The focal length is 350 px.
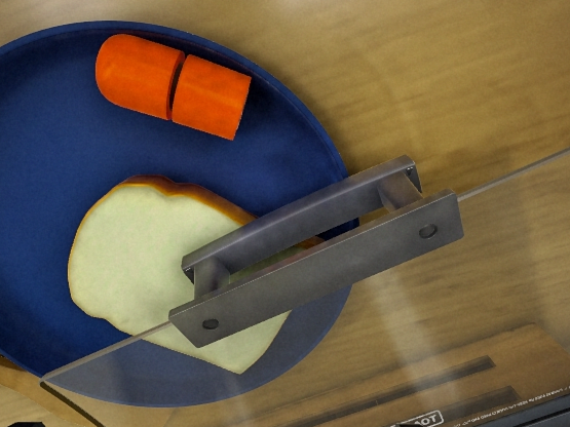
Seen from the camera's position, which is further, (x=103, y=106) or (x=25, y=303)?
(x=25, y=303)

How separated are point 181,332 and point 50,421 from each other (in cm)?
21.7

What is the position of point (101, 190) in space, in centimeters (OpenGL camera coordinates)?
(-10.7, 1.3, -19.9)

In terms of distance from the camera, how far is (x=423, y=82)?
0.625 ft

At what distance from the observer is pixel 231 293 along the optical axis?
0.15 meters

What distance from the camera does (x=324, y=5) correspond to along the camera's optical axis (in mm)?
172

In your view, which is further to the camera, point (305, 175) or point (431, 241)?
point (305, 175)

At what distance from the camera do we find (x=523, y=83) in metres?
0.20

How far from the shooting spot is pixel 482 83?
0.634 feet

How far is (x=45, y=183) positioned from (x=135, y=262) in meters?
0.07

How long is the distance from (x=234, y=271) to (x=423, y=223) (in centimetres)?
10.0

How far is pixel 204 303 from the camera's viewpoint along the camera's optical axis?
15.0 cm

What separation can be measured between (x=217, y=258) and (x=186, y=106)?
77 mm

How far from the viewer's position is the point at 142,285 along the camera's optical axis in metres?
0.20

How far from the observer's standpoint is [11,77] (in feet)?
0.56

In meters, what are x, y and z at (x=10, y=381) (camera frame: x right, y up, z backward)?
(-0.197, -0.121, -0.247)

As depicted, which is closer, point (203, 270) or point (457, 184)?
point (203, 270)

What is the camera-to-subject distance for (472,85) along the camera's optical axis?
193 millimetres

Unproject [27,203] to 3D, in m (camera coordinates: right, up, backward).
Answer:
(-0.151, 0.006, -0.199)

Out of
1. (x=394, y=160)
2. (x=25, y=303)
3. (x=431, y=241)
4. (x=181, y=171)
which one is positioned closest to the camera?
(x=431, y=241)

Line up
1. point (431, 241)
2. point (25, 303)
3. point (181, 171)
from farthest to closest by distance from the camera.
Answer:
point (25, 303)
point (181, 171)
point (431, 241)

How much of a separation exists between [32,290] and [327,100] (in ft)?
0.73

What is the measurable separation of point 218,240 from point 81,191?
0.09 m
